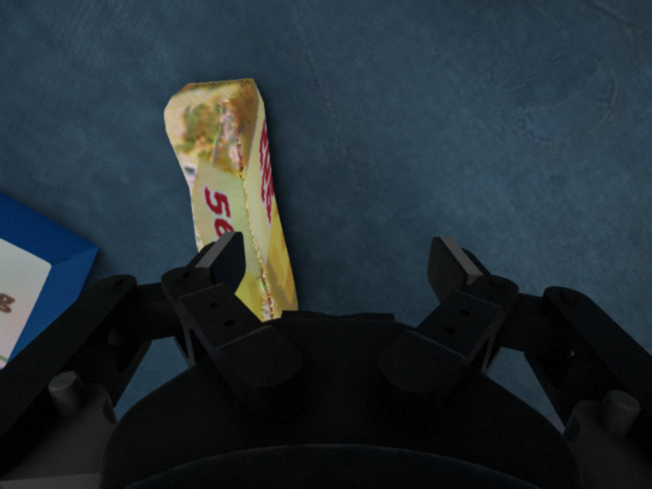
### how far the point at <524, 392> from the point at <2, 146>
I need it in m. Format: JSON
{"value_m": 0.474}

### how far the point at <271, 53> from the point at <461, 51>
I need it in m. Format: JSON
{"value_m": 0.132}

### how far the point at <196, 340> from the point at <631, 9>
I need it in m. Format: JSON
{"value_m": 0.326}

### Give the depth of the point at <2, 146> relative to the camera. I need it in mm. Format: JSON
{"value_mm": 245}

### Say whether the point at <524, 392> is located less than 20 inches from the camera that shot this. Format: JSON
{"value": true}

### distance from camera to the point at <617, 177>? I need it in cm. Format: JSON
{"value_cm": 24.0}

